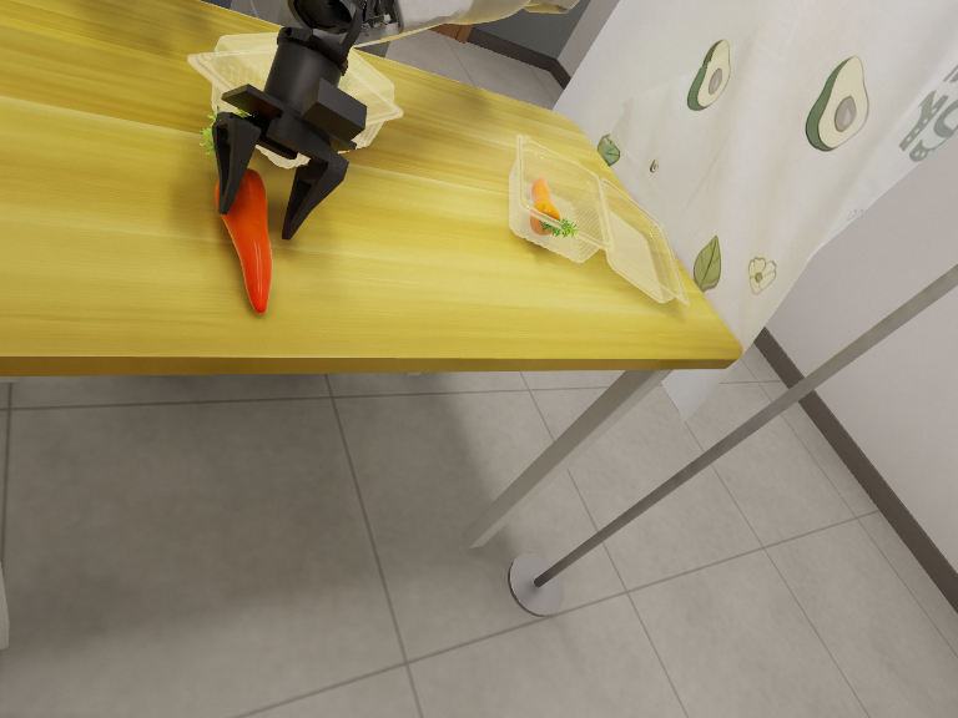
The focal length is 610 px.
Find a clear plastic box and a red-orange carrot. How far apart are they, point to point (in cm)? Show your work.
Clear plastic box: at (628, 221), depth ≈ 96.1 cm
Red-orange carrot: at (258, 269), depth ≈ 50.7 cm
Difference across the image ≈ 44.5 cm
Depth difference = 96.1 − 50.7 = 45.4 cm
Straight-line distance = √(difference across the image² + depth difference²) = √(44.5² + 45.4²) = 63.6 cm
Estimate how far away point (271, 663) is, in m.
1.017
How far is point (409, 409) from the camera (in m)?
1.510
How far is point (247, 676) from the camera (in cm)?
99.0
